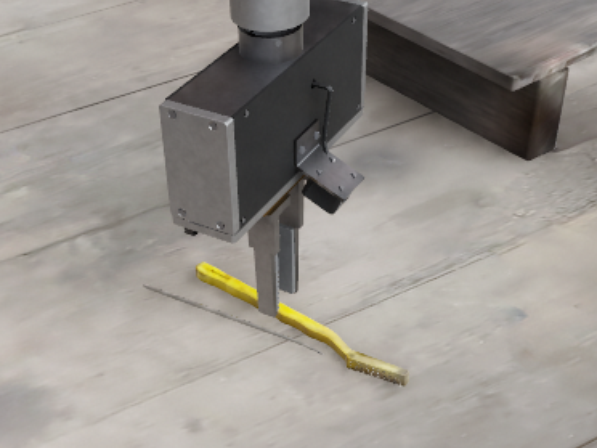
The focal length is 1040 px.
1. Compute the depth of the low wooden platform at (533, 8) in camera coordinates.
93.2 centimetres.
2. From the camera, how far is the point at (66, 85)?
101.7 centimetres.
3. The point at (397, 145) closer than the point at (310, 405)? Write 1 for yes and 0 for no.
0
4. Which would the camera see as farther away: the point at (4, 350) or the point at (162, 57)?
The point at (162, 57).
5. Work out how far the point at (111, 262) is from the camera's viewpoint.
79.0 centimetres.
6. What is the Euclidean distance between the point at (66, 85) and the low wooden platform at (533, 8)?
44.2 centimetres.
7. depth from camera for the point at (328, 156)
62.7 centimetres.
